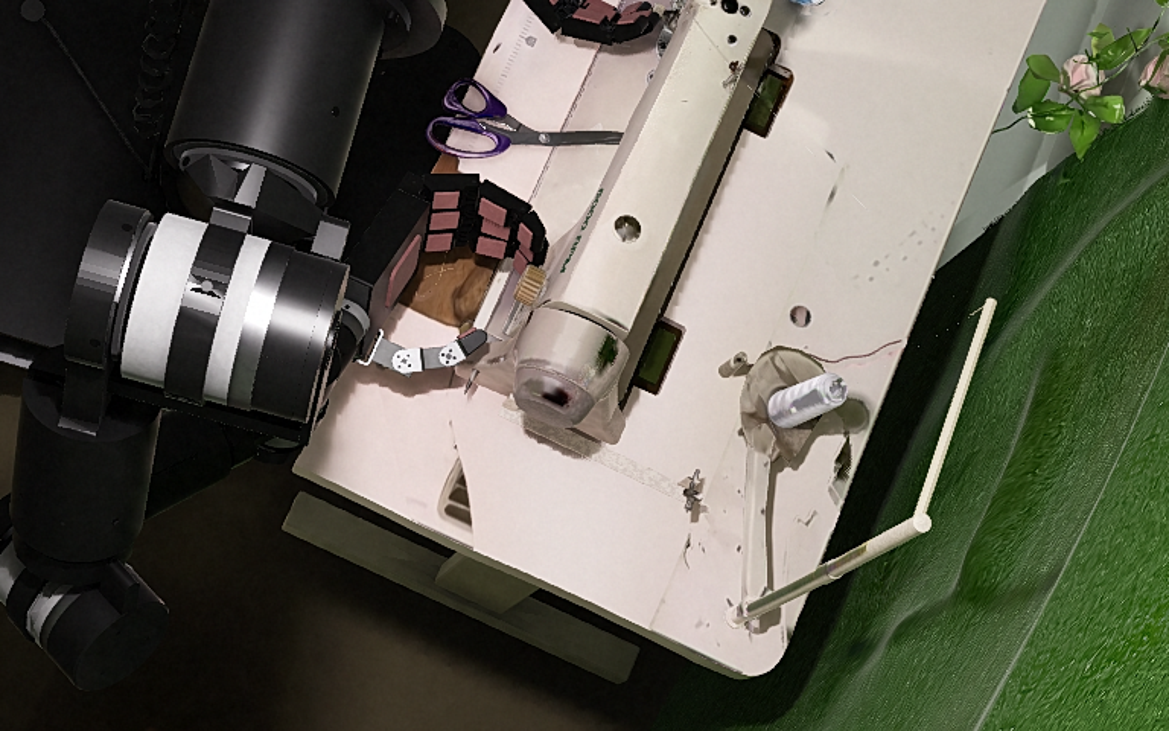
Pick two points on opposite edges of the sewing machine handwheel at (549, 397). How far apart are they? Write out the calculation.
Physical span ≈ 7.8 cm
Opposite edges: (514, 380), (585, 416)
Apparent span = √((585 − 514)² + (416 − 380)²) = 80 px
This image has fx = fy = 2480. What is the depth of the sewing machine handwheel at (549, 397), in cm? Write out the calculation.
Depth = focal length × physical span ÷ apparent span = 2480 × 7.8 ÷ 80 = 241.8 cm
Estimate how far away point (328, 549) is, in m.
3.278
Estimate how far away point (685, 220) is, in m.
2.702
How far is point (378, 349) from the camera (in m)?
2.468
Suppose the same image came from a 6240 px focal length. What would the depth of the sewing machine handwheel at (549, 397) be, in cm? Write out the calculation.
Depth = focal length × physical span ÷ apparent span = 6240 × 7.8 ÷ 80 = 608.4 cm
